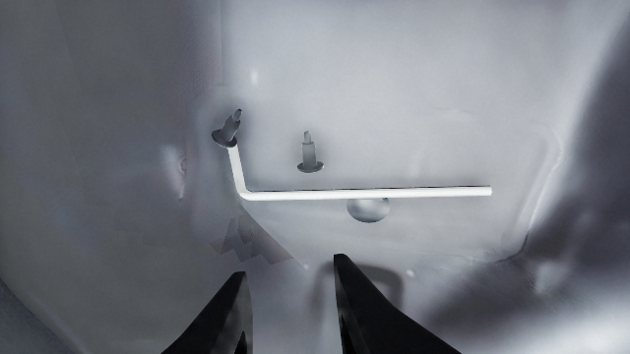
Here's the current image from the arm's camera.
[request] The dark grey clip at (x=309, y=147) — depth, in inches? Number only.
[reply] 7.3
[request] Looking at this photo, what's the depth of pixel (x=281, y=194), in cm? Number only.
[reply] 20.2
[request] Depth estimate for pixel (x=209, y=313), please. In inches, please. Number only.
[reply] 3.5
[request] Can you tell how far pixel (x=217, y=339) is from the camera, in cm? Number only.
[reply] 7.7
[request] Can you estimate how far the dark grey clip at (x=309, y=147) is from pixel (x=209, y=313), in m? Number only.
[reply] 0.106
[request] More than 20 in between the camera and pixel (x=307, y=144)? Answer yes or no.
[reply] no
